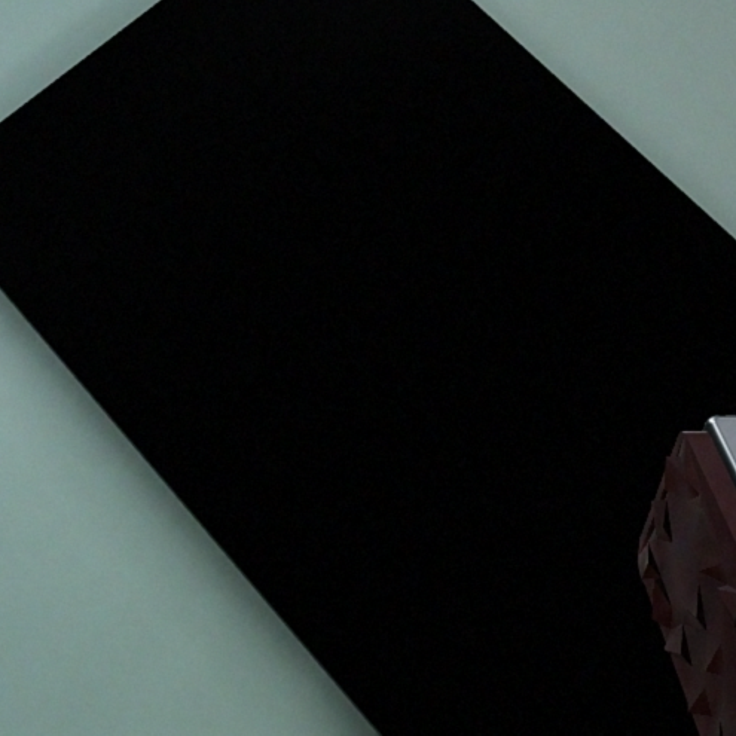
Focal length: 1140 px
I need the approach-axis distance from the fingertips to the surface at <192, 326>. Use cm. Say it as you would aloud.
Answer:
Nine centimetres
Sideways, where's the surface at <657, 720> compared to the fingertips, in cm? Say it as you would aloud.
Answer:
Seven centimetres right
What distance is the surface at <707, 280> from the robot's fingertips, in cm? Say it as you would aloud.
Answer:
Sixteen centimetres
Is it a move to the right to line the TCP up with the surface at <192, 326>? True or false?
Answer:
False
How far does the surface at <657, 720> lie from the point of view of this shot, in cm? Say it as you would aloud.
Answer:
Nineteen centimetres
